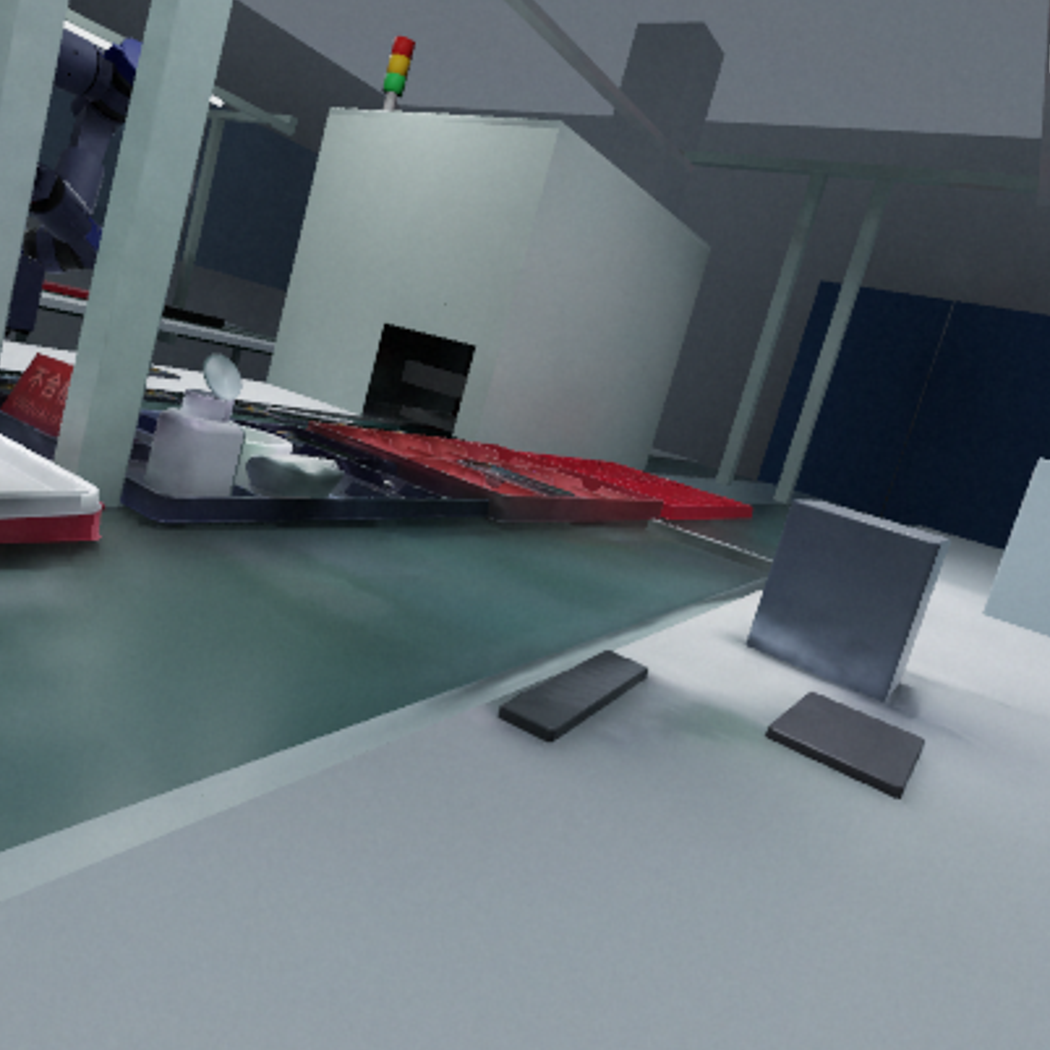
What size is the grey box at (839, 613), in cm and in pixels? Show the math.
True span ≈ 13.6 cm
Opposite edges: (819, 675), (872, 517)
Span in the image = √((872 - 819)² + (675 - 517)²) = 167 px
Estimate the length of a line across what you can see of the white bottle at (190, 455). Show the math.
True span ≈ 7.1 cm
Opposite edges: (151, 447), (237, 466)
Span in the image = √((237 - 151)² + (466 - 447)²) = 88 px
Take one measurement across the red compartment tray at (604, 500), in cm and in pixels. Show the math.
True span ≈ 46.5 cm
Opposite edges: (311, 420), (608, 519)
Span in the image = √((608 - 311)² + (519 - 420)²) = 313 px
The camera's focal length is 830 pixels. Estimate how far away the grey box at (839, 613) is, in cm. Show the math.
Distance from the camera = focal length · true span / span in the image = 830 · 13.6 / 167 = 67.6 cm
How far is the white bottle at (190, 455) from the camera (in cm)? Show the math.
Distance from the camera = focal length · true span / span in the image = 830 · 7.1 / 88 = 67.0 cm
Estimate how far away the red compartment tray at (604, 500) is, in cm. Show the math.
Distance from the camera = focal length · true span / span in the image = 830 · 46.5 / 313 = 123.3 cm
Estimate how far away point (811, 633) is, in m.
0.672
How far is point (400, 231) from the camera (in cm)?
174.7
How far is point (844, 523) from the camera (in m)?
0.660
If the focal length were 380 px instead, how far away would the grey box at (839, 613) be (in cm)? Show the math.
Distance from the camera = focal length · true span / span in the image = 380 · 13.6 / 167 = 30.9 cm
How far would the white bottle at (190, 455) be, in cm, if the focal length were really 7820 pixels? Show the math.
Distance from the camera = focal length · true span / span in the image = 7820 · 7.1 / 88 = 630.9 cm
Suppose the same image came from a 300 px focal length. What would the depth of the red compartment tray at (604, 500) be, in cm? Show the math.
Distance from the camera = focal length · true span / span in the image = 300 · 46.5 / 313 = 44.6 cm
